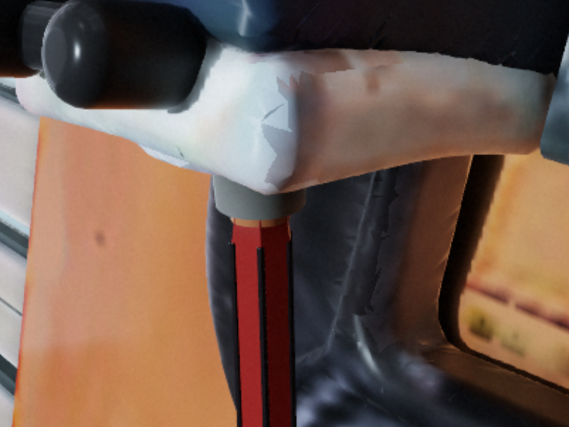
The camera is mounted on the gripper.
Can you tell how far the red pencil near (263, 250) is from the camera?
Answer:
4.3 in
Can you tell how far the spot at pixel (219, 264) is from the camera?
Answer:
8.2 in
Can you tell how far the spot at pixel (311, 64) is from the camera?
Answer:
3.7 in
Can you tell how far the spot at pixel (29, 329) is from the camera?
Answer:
12.3 in
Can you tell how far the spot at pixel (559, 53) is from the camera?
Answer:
4.7 in
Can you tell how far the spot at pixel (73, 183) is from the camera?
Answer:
11.3 in
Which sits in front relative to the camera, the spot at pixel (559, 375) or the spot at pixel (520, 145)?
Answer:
The spot at pixel (520, 145)
